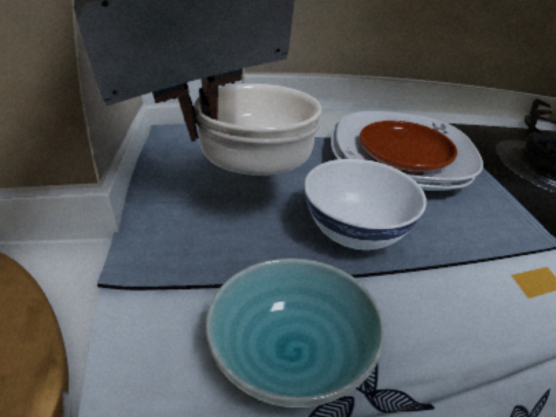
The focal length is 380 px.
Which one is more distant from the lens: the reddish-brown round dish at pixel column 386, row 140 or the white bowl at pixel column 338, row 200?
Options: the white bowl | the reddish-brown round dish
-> the reddish-brown round dish
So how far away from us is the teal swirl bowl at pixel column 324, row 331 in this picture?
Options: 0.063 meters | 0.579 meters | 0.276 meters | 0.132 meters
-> 0.276 meters
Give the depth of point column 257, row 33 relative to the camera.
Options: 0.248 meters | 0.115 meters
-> 0.248 meters
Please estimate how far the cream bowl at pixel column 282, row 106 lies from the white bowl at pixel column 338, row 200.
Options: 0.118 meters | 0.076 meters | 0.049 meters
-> 0.118 meters
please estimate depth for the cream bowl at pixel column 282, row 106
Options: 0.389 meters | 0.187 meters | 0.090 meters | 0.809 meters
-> 0.389 meters
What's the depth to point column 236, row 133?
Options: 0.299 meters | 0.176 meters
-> 0.299 meters
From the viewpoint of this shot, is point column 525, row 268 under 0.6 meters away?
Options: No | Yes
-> Yes
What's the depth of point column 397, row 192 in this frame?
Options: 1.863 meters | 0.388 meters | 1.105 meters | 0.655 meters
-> 0.388 meters
